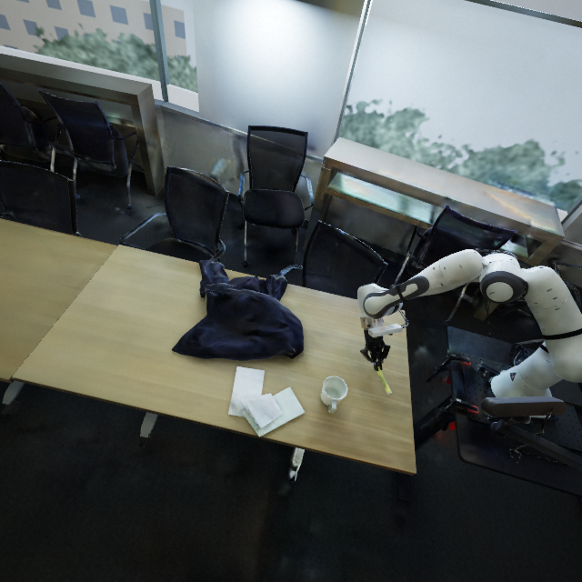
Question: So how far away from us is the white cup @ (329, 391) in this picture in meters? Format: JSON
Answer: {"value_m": 1.32}

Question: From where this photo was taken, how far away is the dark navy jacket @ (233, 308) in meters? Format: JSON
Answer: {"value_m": 1.46}

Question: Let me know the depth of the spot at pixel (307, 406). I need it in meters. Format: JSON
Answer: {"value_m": 1.27}

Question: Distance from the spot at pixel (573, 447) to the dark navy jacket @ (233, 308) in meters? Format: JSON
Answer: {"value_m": 1.42}

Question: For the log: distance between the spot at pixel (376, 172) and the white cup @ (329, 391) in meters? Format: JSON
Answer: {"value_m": 1.61}

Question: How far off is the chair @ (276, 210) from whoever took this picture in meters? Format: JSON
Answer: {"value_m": 2.51}

